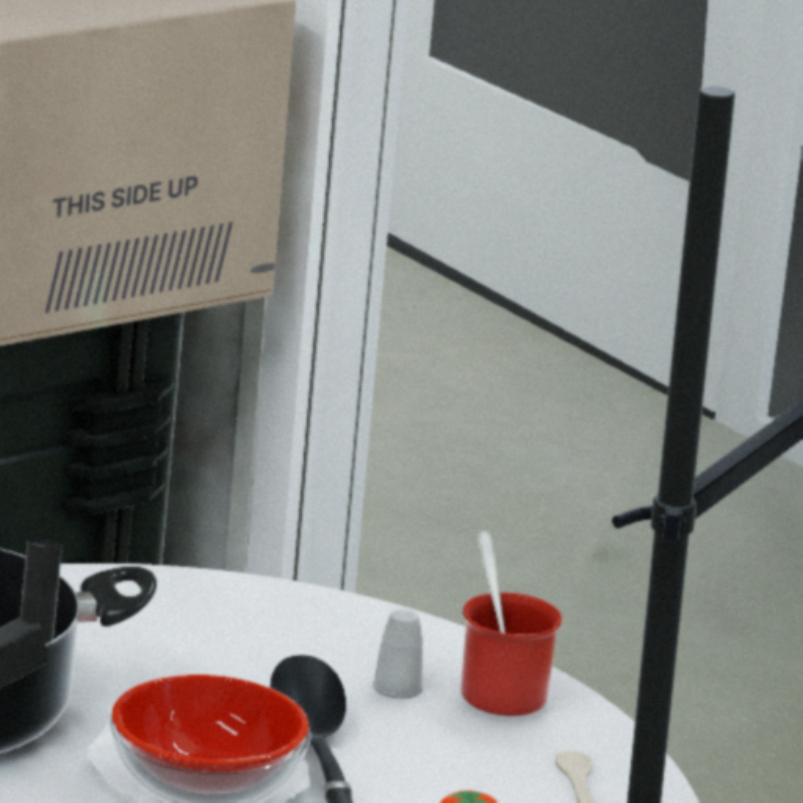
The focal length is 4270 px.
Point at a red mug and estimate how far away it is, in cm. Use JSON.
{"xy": [514, 667], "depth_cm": 371.7}
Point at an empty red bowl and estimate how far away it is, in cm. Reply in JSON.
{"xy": [177, 708], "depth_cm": 362.7}
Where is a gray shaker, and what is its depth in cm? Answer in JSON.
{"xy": [398, 636], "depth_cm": 374.8}
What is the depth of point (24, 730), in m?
3.606
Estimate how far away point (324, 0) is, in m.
4.029
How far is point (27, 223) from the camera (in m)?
3.904
